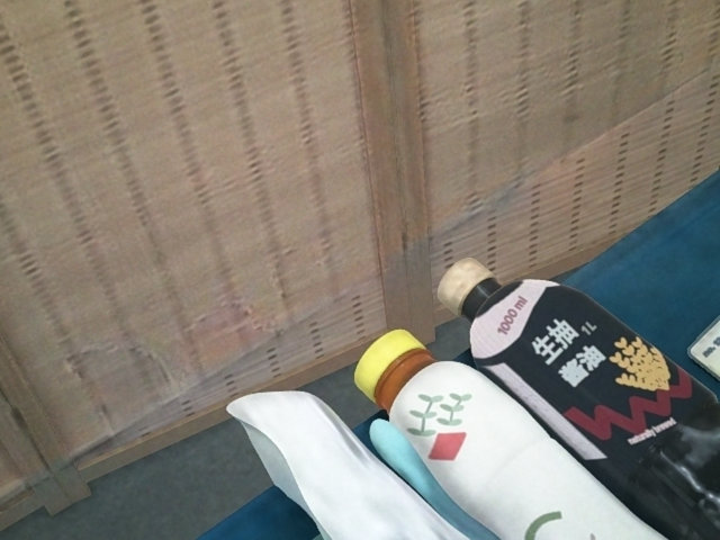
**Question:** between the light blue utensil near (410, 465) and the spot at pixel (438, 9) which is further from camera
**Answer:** The spot at pixel (438, 9).

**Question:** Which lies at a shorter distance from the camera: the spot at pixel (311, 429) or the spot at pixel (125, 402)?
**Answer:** The spot at pixel (311, 429).

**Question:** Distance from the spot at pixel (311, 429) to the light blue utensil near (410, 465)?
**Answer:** 0.06 m.

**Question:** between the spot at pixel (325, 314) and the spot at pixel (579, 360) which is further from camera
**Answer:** The spot at pixel (325, 314).

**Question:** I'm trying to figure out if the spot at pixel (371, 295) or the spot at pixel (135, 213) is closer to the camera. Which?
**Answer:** The spot at pixel (135, 213).

